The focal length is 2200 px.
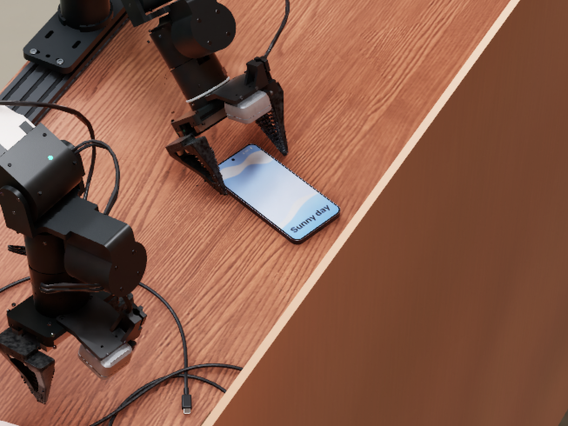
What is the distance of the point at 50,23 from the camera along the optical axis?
2.77 m

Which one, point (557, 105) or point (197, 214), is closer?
point (557, 105)

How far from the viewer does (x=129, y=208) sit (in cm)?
259.9

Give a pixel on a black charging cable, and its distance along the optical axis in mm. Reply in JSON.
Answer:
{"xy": [158, 381], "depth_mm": 2402}

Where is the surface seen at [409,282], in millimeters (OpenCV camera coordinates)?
(95, 53, 1675)

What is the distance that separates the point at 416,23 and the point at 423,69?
88mm

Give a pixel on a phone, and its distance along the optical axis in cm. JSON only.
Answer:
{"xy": [289, 203], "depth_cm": 259.2}

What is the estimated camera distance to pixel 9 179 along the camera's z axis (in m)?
2.09

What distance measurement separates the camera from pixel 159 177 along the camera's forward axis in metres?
2.63

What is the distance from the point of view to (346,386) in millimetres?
1622

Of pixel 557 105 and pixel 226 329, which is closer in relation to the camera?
pixel 557 105

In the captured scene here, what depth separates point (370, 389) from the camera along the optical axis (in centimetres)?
168.4

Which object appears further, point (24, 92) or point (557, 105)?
point (24, 92)

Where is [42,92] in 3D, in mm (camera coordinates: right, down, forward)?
(-299, -149, 2714)

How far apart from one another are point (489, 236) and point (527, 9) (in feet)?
0.75

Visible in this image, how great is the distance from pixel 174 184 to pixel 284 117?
0.15 meters

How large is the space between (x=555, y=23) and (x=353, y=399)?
36.6 cm

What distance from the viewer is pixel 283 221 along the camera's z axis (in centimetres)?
257.3

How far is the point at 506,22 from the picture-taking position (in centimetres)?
165.9
